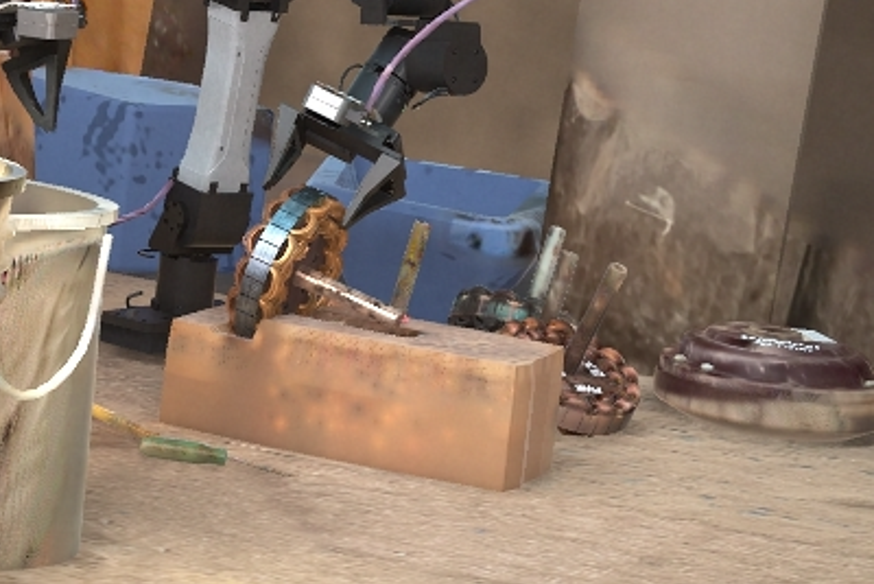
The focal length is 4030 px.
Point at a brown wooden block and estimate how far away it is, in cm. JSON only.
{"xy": [302, 370], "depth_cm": 380.6}
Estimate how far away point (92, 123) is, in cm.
474.4
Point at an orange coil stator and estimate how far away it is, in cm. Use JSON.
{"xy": [400, 294], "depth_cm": 433.0}
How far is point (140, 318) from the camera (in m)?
4.161
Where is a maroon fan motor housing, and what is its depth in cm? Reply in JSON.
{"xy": [704, 368], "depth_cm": 415.8}
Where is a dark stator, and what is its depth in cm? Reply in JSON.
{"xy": [551, 305], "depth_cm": 419.3}
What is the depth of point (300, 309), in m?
3.922
